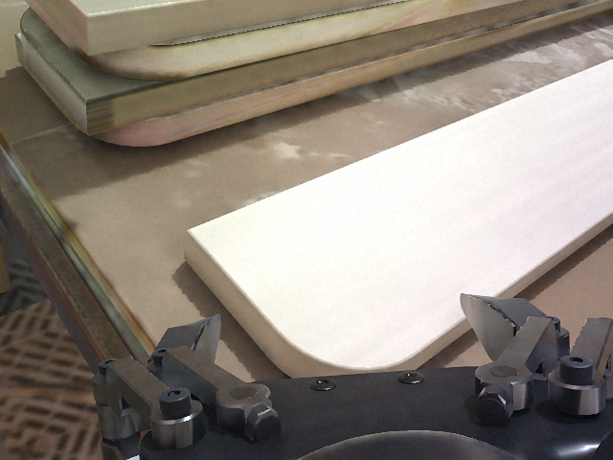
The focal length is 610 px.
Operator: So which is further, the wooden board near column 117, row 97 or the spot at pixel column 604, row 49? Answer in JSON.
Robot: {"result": "spot at pixel column 604, row 49"}
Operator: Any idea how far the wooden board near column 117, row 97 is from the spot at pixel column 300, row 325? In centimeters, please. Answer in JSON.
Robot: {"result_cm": 13.7}
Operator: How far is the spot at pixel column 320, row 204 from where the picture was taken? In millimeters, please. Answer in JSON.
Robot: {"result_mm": 282}
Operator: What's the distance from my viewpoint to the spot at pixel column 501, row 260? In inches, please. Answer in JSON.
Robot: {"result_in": 11.0}
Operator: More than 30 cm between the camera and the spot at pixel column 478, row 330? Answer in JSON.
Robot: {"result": false}
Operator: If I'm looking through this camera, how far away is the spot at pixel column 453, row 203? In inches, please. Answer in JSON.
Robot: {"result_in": 11.9}
